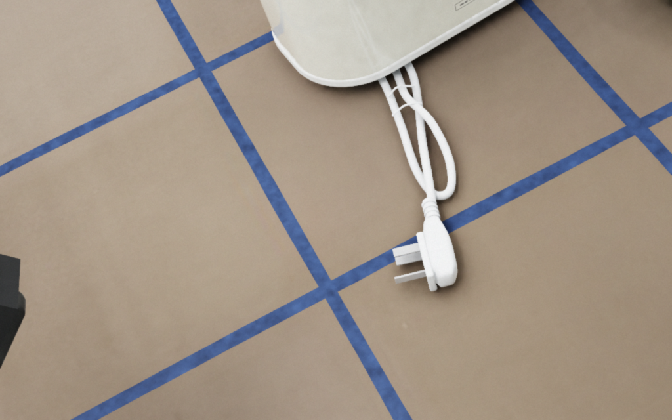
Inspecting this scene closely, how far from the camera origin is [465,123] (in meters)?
0.789

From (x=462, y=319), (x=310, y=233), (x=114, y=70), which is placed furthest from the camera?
(x=114, y=70)

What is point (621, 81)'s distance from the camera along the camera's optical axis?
78.3 centimetres

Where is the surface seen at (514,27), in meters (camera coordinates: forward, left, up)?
(0.832, -0.136, 0.139)

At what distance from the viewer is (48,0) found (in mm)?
953

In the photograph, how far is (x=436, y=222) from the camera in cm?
72.4

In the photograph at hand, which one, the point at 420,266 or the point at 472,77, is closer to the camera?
the point at 420,266

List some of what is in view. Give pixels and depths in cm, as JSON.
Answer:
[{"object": "white power plug", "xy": [432, 255], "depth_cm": 70.7}]

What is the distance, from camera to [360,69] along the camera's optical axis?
0.799m

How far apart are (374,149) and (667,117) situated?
0.676 ft

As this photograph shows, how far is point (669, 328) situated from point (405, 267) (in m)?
0.173

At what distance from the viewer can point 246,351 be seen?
2.356ft

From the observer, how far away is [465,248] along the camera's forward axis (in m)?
0.730

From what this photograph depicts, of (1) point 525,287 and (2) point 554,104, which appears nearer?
(1) point 525,287

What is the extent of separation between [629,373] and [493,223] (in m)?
0.138

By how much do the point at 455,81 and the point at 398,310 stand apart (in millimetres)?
195

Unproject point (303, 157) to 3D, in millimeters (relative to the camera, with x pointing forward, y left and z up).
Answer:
(800, 24, 38)

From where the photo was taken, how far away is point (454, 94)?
31.73 inches
